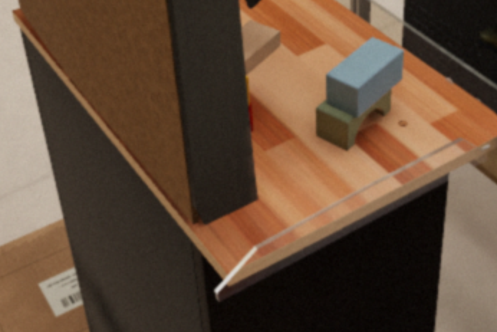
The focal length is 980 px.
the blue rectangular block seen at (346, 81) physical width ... 4.0 centimeters
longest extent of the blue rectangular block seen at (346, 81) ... 6.9 centimeters
